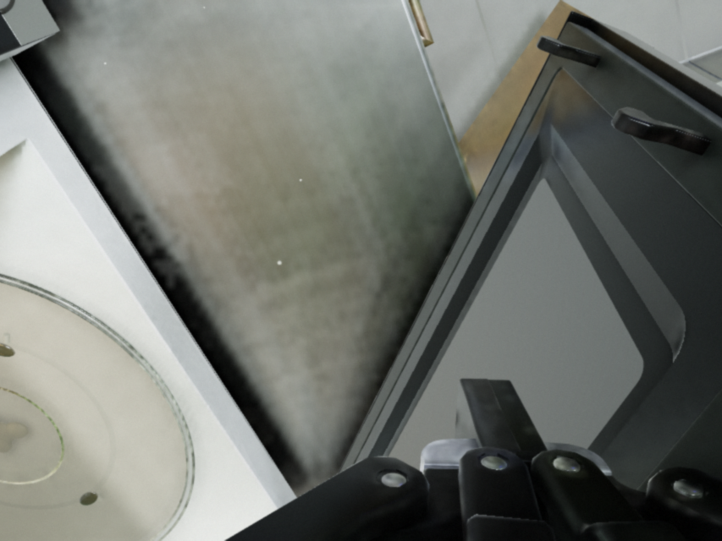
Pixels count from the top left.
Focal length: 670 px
Q: Let me know whether the point at (381, 442) is farther from the camera than 600 mm.
A: No.
Q: Let me know whether the point at (161, 189) is farther from the camera than 700 mm.
A: No.
Q: Let me know whether the point at (71, 97) is farther from the camera than 200 mm.
A: Yes.
Q: Let me know whether the point at (570, 190) is farther from the camera than 110 mm.
A: Yes.
Q: Let me know whether the point at (328, 101) is farther from the camera than 530 mm.
A: No.
Q: Let me know whether the point at (122, 42) is farther from the camera than 610 mm.
A: No.
Q: What's the distance from my viewpoint to the point at (443, 187), in mm? Answer in a sentence.
A: The depth is 391 mm.
